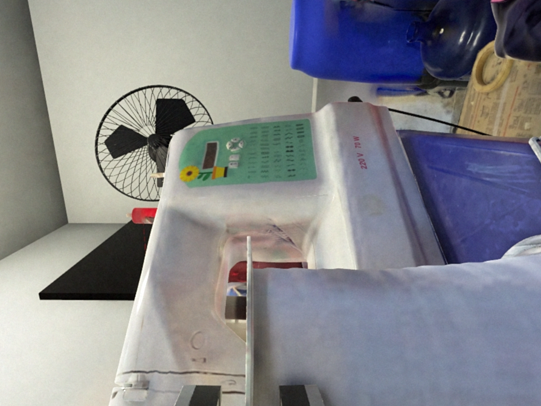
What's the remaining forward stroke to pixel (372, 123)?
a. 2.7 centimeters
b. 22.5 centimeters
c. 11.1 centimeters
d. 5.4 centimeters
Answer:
b. 22.5 centimeters
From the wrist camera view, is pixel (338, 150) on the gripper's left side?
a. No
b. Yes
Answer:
a. No
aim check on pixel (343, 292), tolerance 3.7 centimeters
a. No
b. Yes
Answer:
a. No
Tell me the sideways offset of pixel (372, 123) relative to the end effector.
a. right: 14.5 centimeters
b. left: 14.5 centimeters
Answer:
a. right: 14.5 centimeters
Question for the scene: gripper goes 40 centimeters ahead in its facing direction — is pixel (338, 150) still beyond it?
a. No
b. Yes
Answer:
a. No
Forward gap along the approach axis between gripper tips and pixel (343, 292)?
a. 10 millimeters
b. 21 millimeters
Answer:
b. 21 millimeters
